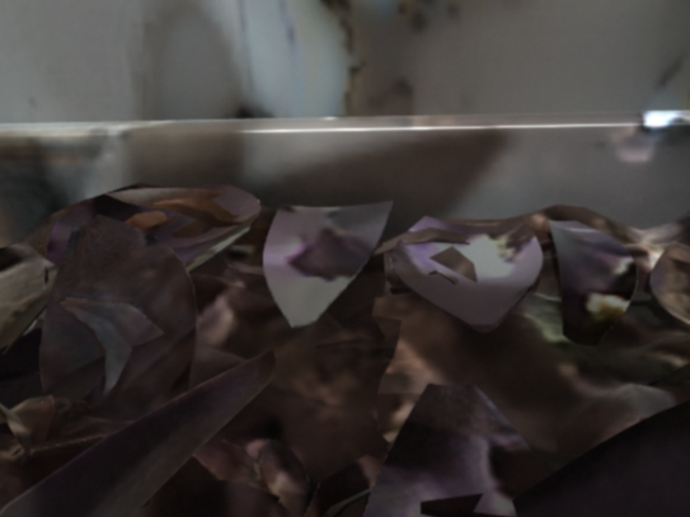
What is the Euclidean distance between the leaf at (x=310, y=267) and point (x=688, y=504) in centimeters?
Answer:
9.1
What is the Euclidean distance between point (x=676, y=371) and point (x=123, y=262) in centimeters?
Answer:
9.3
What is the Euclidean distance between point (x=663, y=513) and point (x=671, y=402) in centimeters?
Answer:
3.8
